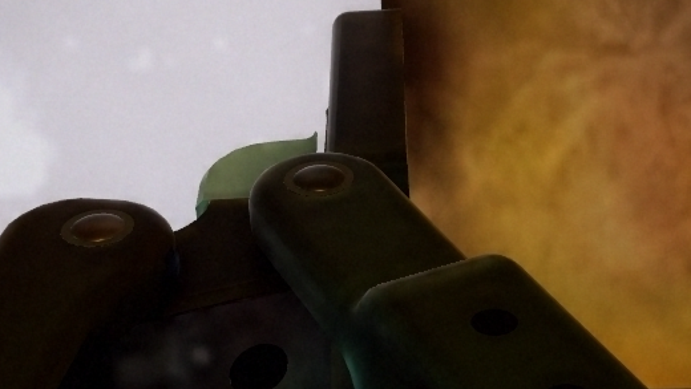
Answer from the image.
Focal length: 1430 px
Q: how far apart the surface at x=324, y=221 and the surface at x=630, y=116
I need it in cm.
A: 5.9
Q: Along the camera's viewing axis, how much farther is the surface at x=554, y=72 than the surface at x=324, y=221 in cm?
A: 4.7
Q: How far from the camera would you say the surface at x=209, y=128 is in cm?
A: 24.7
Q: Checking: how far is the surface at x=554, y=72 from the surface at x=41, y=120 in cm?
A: 11.4
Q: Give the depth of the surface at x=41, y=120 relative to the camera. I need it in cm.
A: 24.6
